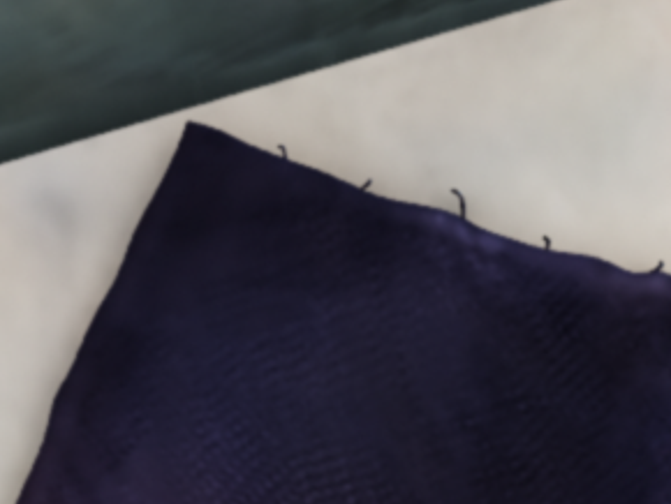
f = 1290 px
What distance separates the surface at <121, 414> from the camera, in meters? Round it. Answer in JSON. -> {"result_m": 0.23}
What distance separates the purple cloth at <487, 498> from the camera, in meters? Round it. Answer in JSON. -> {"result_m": 0.23}
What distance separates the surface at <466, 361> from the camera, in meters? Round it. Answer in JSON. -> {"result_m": 0.24}
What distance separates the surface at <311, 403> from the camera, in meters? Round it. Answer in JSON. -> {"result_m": 0.23}
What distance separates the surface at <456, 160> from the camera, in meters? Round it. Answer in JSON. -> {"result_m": 0.26}
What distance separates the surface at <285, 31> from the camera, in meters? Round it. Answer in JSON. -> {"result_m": 0.26}
